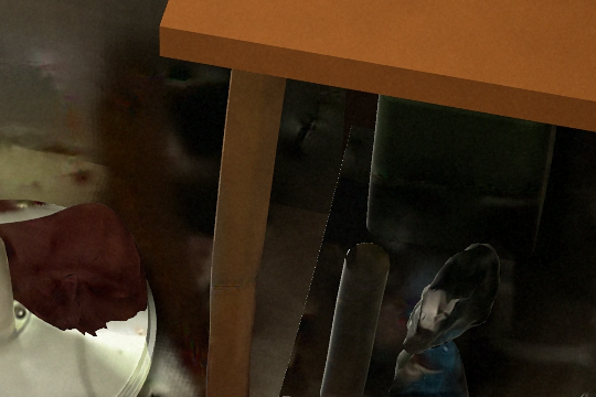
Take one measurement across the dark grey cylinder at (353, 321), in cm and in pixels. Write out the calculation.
True size ≈ 3.8 cm
Edge pixels: (333, 317), (377, 326)
Size in the image = √((377 - 333)² + (326 - 317)²) = 45 px
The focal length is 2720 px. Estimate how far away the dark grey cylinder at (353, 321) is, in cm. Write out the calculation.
Depth = focal length × true size / size in the image = 2720 × 3.8 / 45 = 229.7 cm
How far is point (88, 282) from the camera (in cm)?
279.8
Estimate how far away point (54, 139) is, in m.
2.992
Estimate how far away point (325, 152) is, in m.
2.896
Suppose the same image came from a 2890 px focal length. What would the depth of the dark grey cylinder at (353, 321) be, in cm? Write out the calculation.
Depth = focal length × true size / size in the image = 2890 × 3.8 / 45 = 244.0 cm
